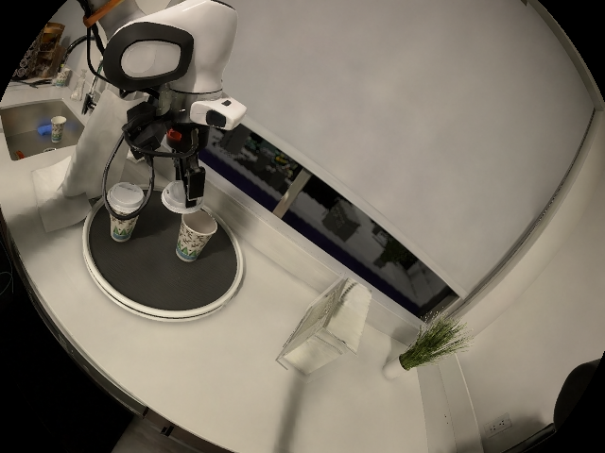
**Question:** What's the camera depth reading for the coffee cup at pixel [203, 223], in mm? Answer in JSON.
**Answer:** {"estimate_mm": 527}

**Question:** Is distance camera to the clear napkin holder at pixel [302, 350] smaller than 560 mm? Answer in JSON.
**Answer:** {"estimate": true}

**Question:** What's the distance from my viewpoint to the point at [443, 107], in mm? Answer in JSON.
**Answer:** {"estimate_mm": 549}

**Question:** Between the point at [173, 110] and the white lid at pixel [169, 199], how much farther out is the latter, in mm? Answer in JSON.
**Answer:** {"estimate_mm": 126}

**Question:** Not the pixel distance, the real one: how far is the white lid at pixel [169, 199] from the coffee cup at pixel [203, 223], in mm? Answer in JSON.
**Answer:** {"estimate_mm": 159}

